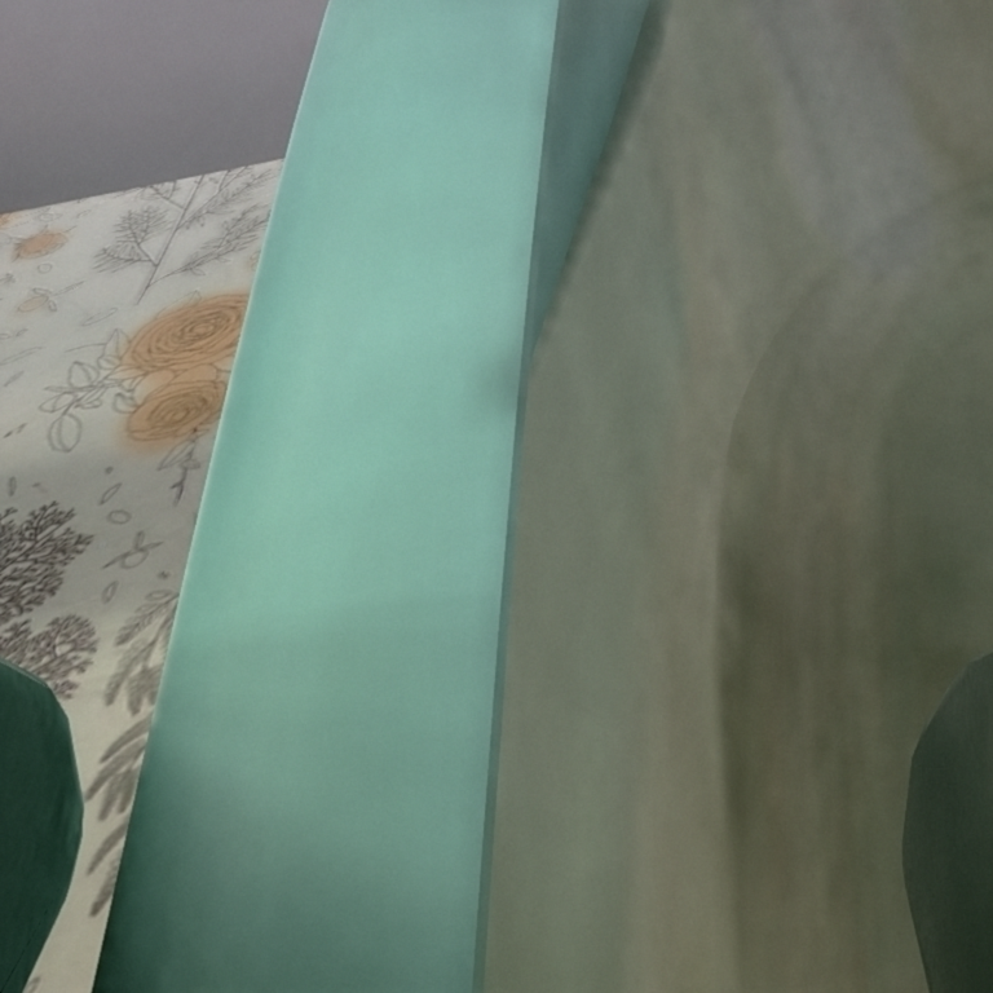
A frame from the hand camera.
Relative to the gripper, where exactly is the spot at pixel (x=88, y=728): left/right, above/below, ahead/behind?
4.0 inches to the left / 5.0 inches down / 6.8 inches forward
alignment move for the spot at pixel (x=523, y=166)?
0.1 inches to the right / 0.9 inches up
How far are you from the spot at pixel (x=667, y=239)? Measure from the fingertips.
6.4 inches
How far is the spot at pixel (x=523, y=166) in front of your fingers, counting only the gripper's forward direction?
0.6 inches
